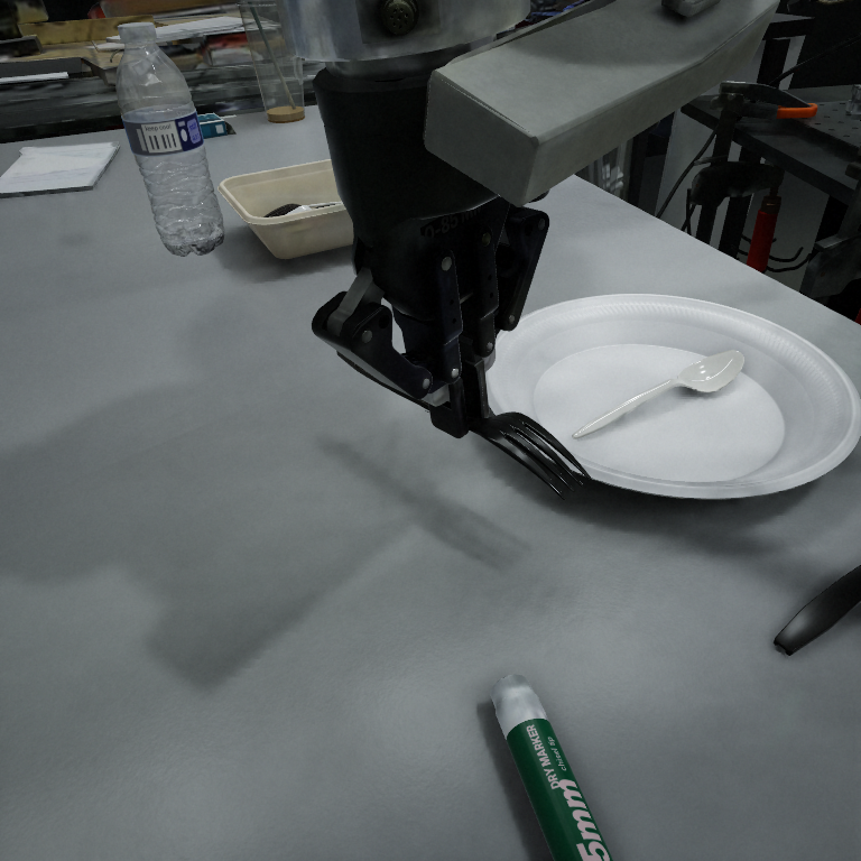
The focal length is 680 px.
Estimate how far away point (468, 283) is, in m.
0.304
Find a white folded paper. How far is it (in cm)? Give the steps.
Pixel: (64, 174)
Edges: (3, 173), (109, 163)
Span in the image = √((109 - 3)² + (173 - 163)²) = 106 px
Real span ≈ 13.9 cm
Distance from the camera = focal length × real span / span in the image = 680 × 13.9 / 106 = 89.2 cm
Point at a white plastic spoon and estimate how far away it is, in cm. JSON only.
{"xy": [714, 375], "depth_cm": 46.4}
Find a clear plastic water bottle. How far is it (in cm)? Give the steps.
Pixel: (151, 109)
Edges: (134, 156), (203, 139)
Span in the image = √((203 - 134)² + (156 - 139)²) = 71 px
Real span ≈ 6.3 cm
Distance from the camera = focal length × real span / span in the image = 680 × 6.3 / 71 = 60.3 cm
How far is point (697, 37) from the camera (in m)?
0.205
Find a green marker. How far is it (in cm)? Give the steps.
Pixel: (510, 699)
Edges: (523, 784), (569, 763)
Span in the image = √((569 - 523)² + (784 - 763)²) = 51 px
Real span ≈ 1.8 cm
Distance from the camera = focal length × real span / span in the image = 680 × 1.8 / 51 = 24.0 cm
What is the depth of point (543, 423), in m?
0.431
